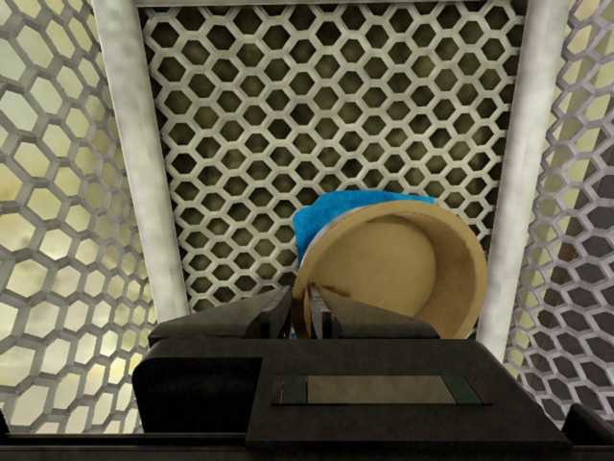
Give me the range from the camera to the surface at x=224, y=140. Use cm. Digits only. Answer: 20.4
distance from camera to the mesh container at x=363, y=106, in cm? Digits only. Answer: 20.7
Is it the surface at x=482, y=438 or the surface at x=534, y=280 that's closer to the camera? Answer: surface at x=482, y=438
How far is the surface at x=412, y=262 from me, looking through this camera, in cm? Digits only. Answer: 15.1
Need the farther of the surface at x=400, y=206 and the surface at x=194, y=320 from the camera. Answer: surface at x=400, y=206
